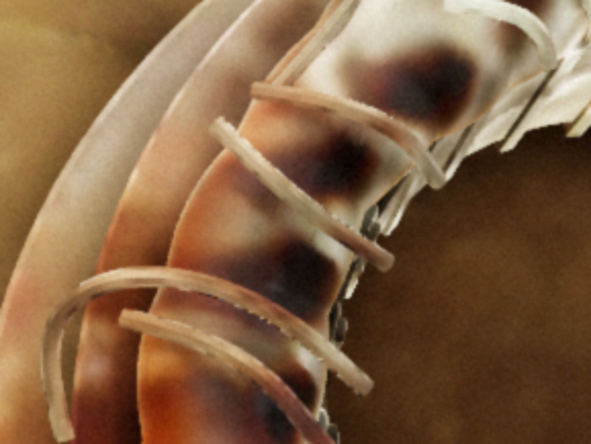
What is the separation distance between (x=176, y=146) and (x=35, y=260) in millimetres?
22

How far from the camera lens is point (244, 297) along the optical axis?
63 millimetres

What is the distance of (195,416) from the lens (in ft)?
0.216

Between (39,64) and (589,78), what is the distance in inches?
2.44

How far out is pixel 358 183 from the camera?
0.072 metres

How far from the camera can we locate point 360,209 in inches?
2.89

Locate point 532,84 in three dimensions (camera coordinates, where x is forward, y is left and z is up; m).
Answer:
(0.086, -0.019, 0.011)

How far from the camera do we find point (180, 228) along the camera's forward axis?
71 mm

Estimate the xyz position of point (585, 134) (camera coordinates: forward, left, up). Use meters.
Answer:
(0.120, -0.033, 0.010)

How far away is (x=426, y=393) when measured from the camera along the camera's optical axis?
0.371ft

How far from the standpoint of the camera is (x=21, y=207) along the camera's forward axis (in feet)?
0.382

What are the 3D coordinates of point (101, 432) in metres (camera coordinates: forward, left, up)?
(0.075, 0.014, -0.015)

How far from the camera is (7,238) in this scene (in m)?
0.116

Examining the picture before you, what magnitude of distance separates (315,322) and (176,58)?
0.125 ft

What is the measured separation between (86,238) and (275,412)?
35mm

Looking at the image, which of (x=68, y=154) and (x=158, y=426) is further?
(x=68, y=154)

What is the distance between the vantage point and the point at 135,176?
0.262ft

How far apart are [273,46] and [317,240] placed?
0.020m
